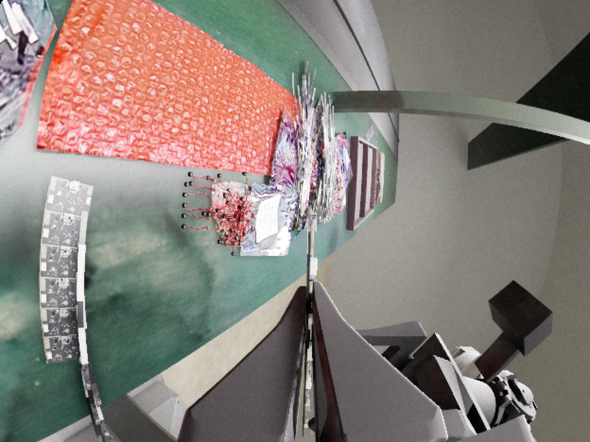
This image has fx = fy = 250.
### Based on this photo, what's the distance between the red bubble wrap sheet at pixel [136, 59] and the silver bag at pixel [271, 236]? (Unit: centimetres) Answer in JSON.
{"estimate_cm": 28.3}

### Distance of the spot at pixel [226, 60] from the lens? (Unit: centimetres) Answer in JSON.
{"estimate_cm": 23.8}

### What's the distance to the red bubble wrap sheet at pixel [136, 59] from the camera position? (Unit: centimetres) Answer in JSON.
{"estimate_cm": 14.4}

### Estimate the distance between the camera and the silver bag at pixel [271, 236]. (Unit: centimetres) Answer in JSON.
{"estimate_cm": 36.6}

